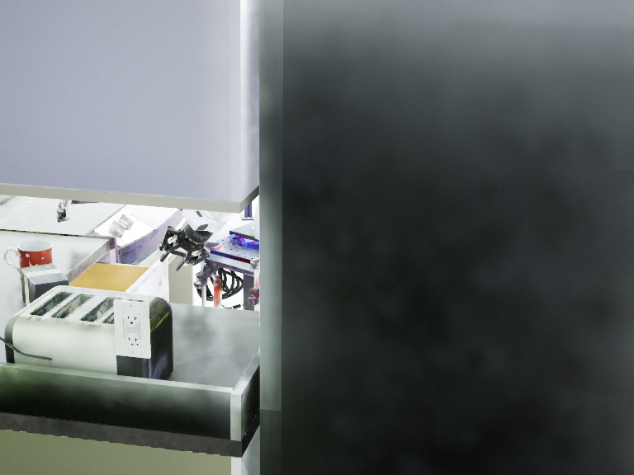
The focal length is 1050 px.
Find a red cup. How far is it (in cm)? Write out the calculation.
Pixel: (40, 256)
Opposite edges: (6, 262), (51, 249)
Apparent span = √((51 − 6)² + (262 − 249)²) = 47 px
Real span ≈ 13.0 cm
Distance = focal length × real span ÷ apparent span = 1050 × 13.0 ÷ 47 = 290.4 cm
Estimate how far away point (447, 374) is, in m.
1.952
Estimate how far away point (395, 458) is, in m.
2.025
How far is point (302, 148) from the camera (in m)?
1.874
